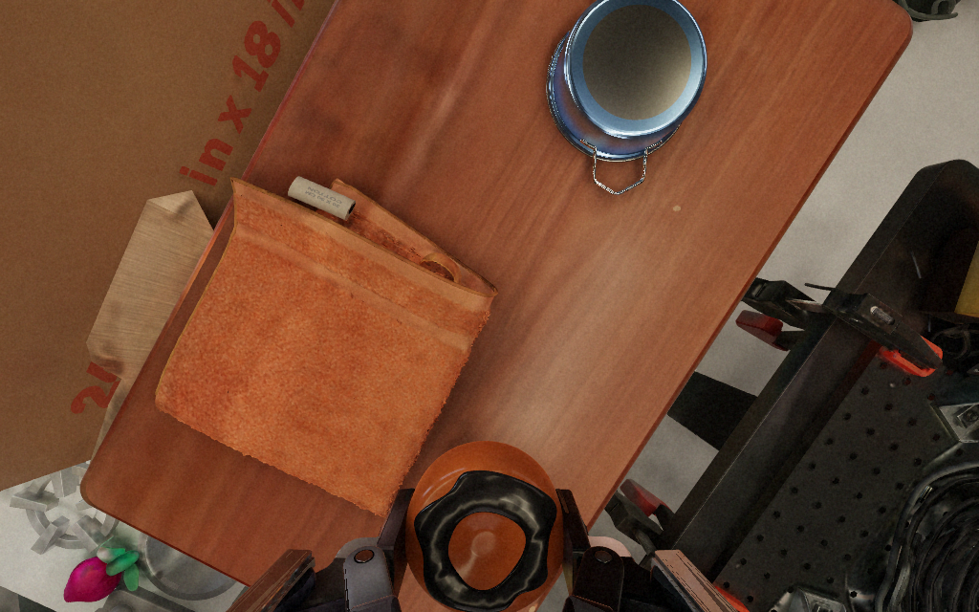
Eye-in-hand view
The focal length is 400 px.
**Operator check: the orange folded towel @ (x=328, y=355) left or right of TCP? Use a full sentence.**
Aligning the TCP with the orange folded towel @ (x=328, y=355) requires a shift to the left.

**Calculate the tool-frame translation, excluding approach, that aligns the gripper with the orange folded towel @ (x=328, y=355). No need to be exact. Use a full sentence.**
It's 10 cm to the left and 4 cm up in the gripper's frame.

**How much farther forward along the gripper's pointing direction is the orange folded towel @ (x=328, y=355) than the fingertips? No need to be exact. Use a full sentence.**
The remaining forward travel before the fingers are even with the orange folded towel @ (x=328, y=355) is 9 cm.

